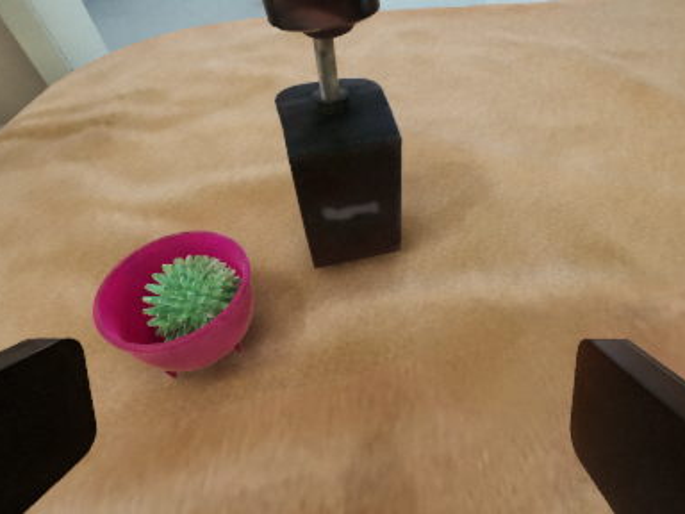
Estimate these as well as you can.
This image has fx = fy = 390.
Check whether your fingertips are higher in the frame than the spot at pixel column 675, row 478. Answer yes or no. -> yes
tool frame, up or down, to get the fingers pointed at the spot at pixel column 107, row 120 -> up
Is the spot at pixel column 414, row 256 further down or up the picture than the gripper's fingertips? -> up
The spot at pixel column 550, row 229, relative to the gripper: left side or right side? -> right
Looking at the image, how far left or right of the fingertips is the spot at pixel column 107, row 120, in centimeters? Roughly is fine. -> 22 cm to the left
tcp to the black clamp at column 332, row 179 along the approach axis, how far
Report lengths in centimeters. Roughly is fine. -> about 9 cm
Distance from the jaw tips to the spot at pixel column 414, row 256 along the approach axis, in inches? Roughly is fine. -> about 5 in
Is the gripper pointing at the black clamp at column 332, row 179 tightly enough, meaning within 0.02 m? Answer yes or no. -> no
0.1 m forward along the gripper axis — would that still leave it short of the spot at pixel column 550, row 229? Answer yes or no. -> yes
